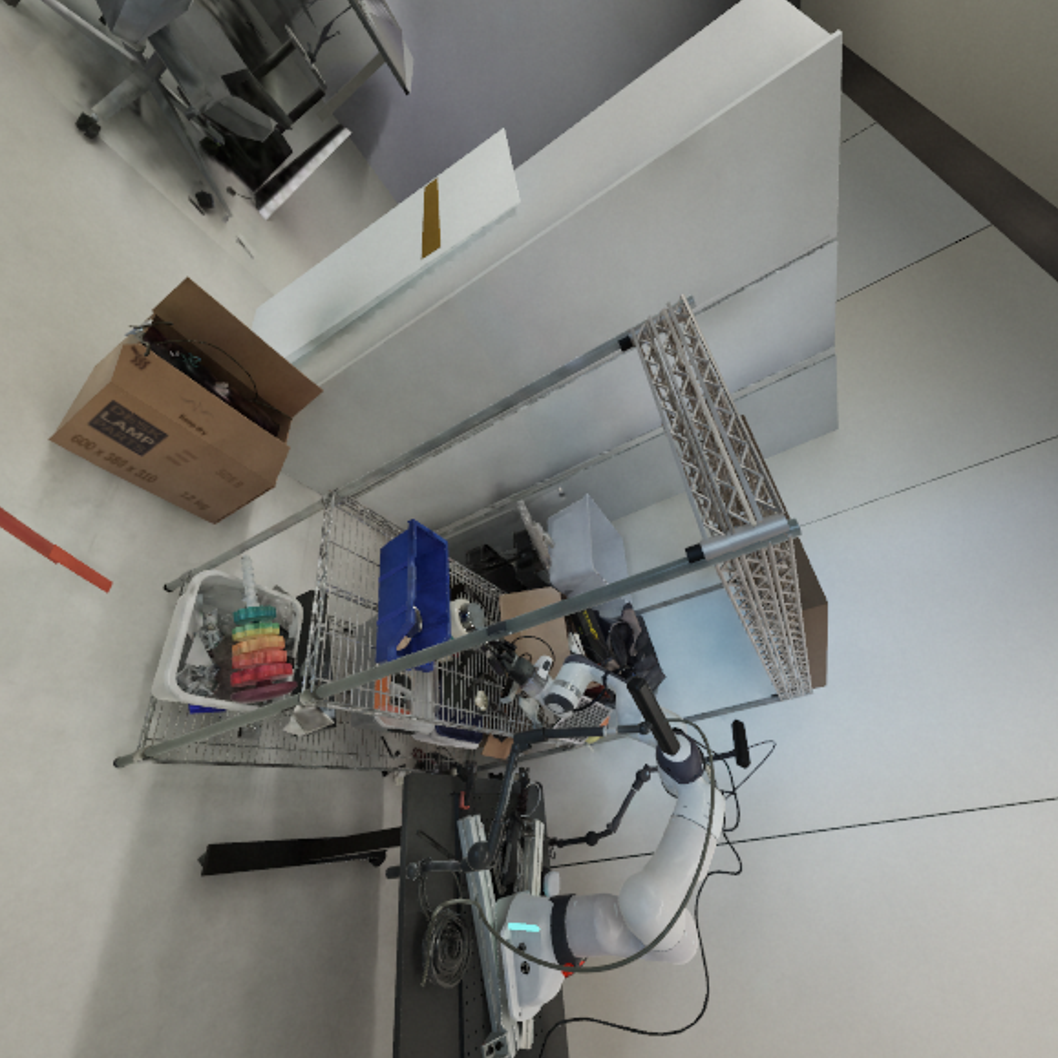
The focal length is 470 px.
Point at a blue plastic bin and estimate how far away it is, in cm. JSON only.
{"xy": [423, 576], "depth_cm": 127.4}
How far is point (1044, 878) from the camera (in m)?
1.34
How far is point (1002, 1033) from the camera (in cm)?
127.5
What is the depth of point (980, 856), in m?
1.42
